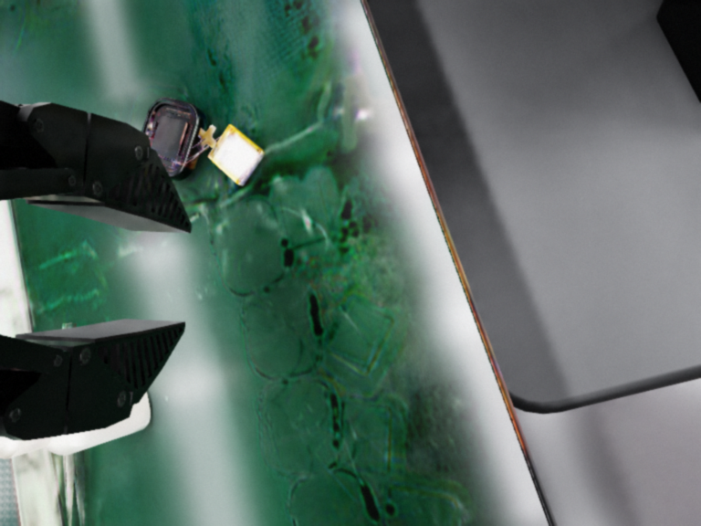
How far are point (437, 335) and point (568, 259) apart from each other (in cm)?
32.9

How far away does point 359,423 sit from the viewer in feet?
0.73

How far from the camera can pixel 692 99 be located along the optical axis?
44.8 centimetres

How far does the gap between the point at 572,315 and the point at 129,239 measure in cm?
42.3

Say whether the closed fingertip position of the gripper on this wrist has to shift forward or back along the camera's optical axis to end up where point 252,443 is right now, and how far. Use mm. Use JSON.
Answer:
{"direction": "forward", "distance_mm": 41}

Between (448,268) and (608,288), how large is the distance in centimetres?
33.3

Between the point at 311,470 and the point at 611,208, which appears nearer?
the point at 311,470

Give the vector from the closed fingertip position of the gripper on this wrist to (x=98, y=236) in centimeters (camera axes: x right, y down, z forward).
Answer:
(-8.0, -2.3, 9.4)

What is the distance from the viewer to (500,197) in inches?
19.92

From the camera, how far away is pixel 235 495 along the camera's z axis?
0.797ft

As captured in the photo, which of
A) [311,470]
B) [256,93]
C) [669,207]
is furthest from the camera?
[669,207]

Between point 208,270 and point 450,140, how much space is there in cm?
36.8

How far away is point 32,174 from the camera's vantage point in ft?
0.34

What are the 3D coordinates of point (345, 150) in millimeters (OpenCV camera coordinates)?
(-3, -59, 235)

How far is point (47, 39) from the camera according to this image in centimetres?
32.8

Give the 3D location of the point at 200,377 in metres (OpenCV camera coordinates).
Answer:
(-0.086, 0.065, 0.257)

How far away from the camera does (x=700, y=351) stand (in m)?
0.43

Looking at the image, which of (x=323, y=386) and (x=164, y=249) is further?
(x=164, y=249)

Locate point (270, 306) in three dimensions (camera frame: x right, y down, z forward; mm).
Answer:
(-43, 24, 244)

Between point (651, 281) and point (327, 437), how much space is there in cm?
38.9

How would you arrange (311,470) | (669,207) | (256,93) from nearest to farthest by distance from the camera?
(311,470) → (256,93) → (669,207)

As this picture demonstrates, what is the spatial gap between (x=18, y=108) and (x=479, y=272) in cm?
46.3

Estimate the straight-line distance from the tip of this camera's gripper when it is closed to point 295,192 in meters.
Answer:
0.08

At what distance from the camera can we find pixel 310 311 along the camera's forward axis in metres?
0.23

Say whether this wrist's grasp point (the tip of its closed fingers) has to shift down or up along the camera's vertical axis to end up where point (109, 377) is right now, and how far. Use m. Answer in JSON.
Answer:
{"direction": "down", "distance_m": 0.030}

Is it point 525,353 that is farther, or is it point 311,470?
point 525,353

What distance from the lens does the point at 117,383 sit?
147 mm
